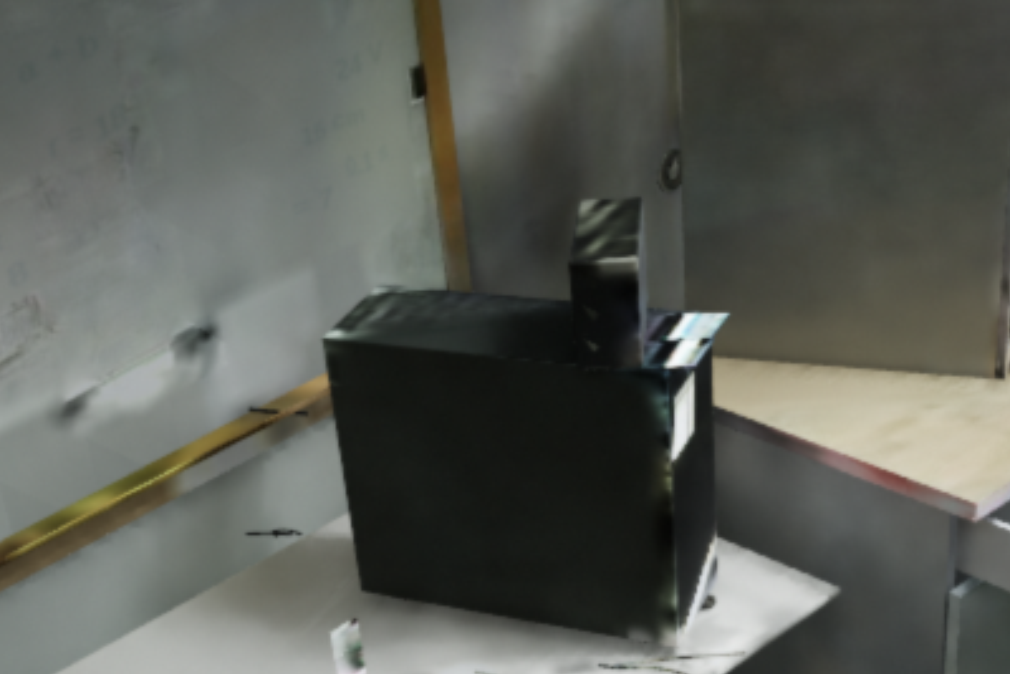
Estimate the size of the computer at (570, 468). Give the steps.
True size ≈ 51.7 cm
Edges: (338, 449), (714, 481)
Size in pixels = √((714 - 338)² + (481 - 449)²) = 377 px
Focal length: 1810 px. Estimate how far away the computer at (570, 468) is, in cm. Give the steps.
Depth = focal length · true size / size in pixels = 1810 · 51.7 / 377 = 248.2 cm
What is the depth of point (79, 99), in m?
2.382
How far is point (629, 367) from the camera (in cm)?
225.1
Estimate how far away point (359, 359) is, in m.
2.449
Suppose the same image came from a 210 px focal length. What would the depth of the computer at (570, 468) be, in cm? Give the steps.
Depth = focal length · true size / size in pixels = 210 · 51.7 / 377 = 28.8 cm
